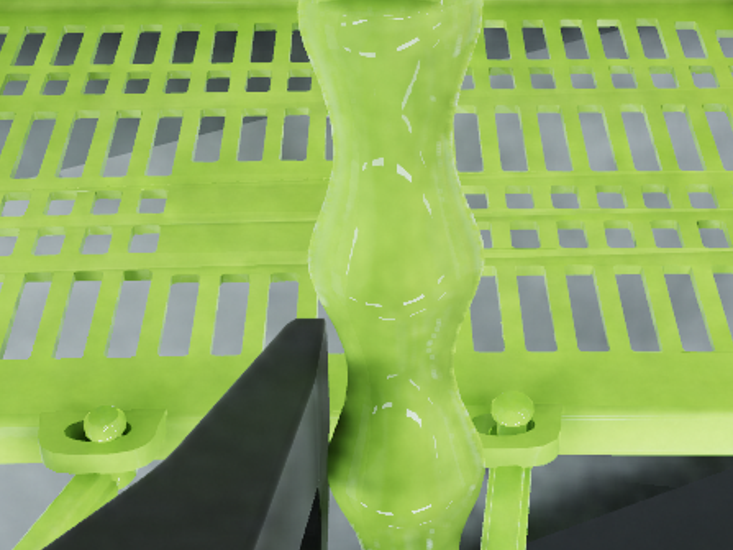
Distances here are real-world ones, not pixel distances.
The segment joining pixel (251,23) and pixel (715,199) has a length of 15.6 cm.
For the green basket at (402,268) versus pixel (715,199), the deeper object is pixel (715,199).
Between pixel (300,66) and pixel (79,416), the one lying at greater depth is pixel (300,66).
The actual distance between pixel (515,334) and the green basket at (402,268) is close to 21.9 cm.
Of pixel (251,23) and pixel (515,334), the one sitting further away is pixel (251,23).
